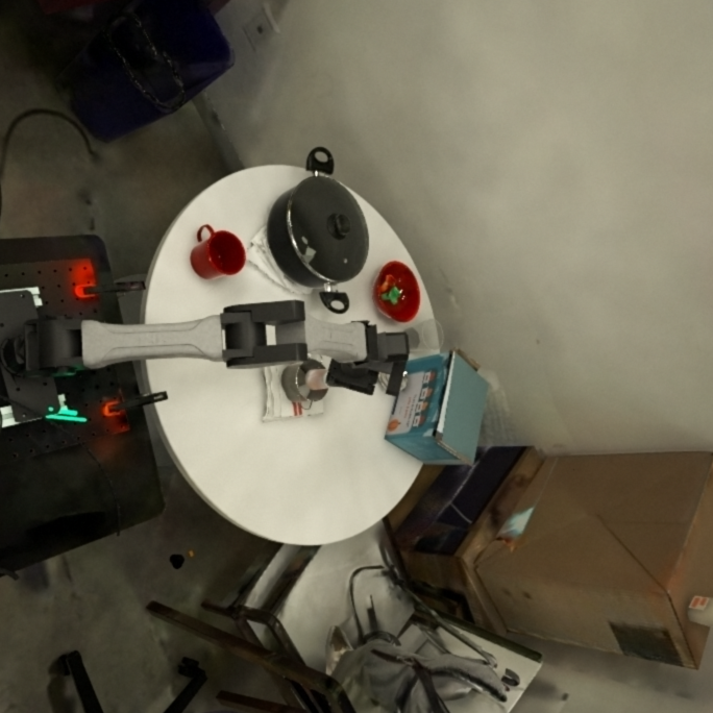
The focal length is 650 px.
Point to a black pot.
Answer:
[289, 259]

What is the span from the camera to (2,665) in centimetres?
165.5

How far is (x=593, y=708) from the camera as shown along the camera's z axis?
1.738m

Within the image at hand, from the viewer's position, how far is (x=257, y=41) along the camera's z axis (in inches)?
79.72

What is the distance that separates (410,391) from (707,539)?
0.844 metres

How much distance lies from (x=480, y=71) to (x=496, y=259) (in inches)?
20.19

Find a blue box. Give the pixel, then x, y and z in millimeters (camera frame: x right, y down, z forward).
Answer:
(436, 410), at (197, 133, 1596)

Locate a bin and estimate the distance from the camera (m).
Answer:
(118,64), 1.723 m

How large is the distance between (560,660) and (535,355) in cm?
92.1

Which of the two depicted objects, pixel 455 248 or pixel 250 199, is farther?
pixel 455 248

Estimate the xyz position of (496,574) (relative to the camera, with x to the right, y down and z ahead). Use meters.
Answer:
(0.391, 0.610, 1.789)

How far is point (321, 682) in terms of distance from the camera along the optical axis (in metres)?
1.410

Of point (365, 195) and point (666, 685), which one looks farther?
point (365, 195)

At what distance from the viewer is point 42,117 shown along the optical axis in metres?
1.917

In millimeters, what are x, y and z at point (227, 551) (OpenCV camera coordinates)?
(-435, 661, 2158)

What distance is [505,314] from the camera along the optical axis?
6.543 feet

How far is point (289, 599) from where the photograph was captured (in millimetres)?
1577

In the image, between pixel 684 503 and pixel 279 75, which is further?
pixel 279 75

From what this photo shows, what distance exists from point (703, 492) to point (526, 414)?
60.4 cm

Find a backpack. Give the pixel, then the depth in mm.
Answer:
(380,688), 1522 mm

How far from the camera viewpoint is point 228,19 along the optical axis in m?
2.049
